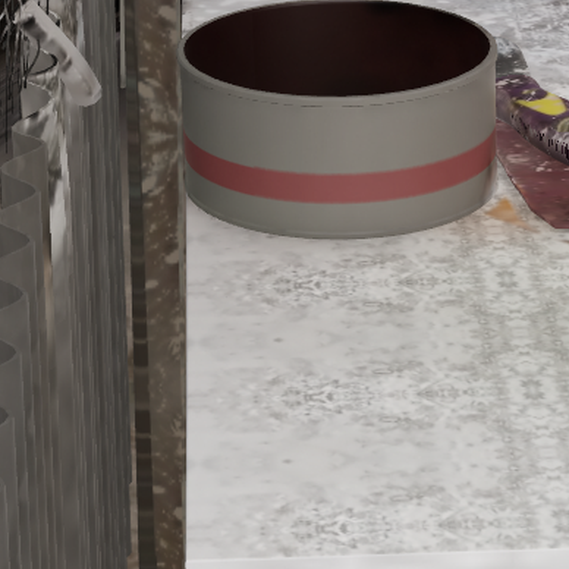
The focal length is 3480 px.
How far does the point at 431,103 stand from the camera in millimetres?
1780

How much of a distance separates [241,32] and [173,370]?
724mm

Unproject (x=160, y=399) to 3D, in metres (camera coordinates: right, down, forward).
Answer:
(-0.093, 0.086, 2.606)

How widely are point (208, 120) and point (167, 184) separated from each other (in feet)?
2.412

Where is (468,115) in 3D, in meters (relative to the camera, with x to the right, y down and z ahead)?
(0.095, -0.088, 1.803)

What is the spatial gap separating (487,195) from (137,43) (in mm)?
701

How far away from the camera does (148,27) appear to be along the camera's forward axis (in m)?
2.491

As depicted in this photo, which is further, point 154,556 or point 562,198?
point 154,556

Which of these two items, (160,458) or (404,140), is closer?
(404,140)

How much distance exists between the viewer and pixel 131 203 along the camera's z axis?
100.21 inches

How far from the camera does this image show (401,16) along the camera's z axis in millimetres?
1913

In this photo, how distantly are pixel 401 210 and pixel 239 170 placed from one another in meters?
0.086

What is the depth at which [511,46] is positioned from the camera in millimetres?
2030

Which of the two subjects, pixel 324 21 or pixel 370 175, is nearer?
pixel 370 175

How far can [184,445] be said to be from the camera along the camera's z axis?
103.28 inches

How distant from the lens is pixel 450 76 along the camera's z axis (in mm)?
1905

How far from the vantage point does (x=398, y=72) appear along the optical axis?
6.324 ft
